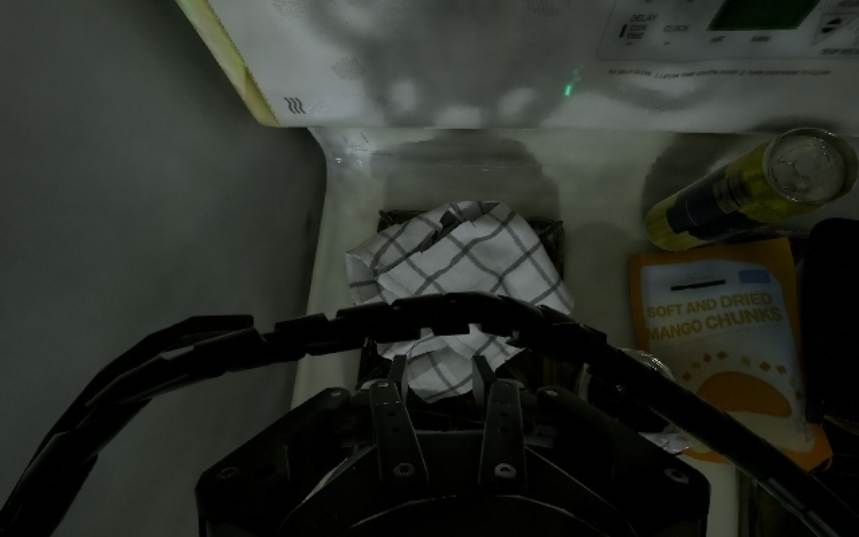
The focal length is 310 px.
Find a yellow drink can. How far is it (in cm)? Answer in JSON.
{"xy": [796, 159], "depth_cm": 20.7}
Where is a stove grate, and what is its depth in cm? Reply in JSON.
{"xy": [546, 234], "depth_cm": 32.4}
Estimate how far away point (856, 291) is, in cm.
26.7
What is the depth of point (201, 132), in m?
0.246
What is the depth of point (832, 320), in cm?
26.5
